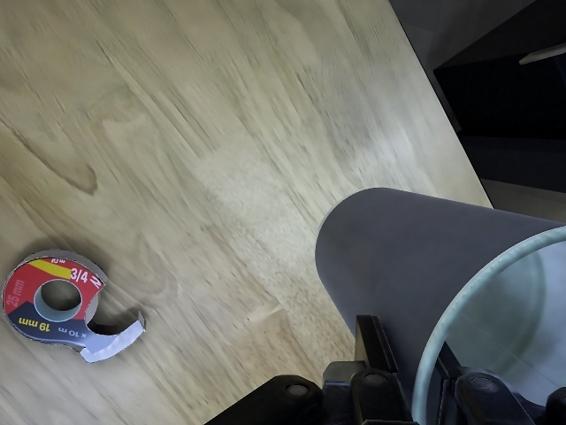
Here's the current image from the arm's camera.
I'd like to know the distance between pixel (507, 27) and pixel (374, 124).
A) 77 cm B) 50 cm C) 32 cm D) 118 cm
Answer:
A) 77 cm
Determine whether the tape dispenser at (16, 289) is located at a distance greater than 20 cm from the camera.
A) No B) Yes
Answer:
B) Yes
Which is farther from the spot the photo was taken from, pixel (65, 175) or pixel (418, 288)?
A) pixel (418, 288) B) pixel (65, 175)
Answer:
B) pixel (65, 175)
Is pixel (111, 189) at less than 70 cm from the camera?
A) Yes B) No
Answer:
A) Yes
20 cm: is pixel (374, 124) farther than that from the camera?
A) Yes B) No
Answer:
A) Yes
If I'm looking through this camera, how far away is pixel (194, 177)?
A) 132 cm B) 69 cm C) 36 cm D) 253 cm
Answer:
C) 36 cm
From this vantage point, how far off is pixel (507, 27)?
A) 99 cm B) 930 cm C) 209 cm D) 441 cm
Answer:
A) 99 cm
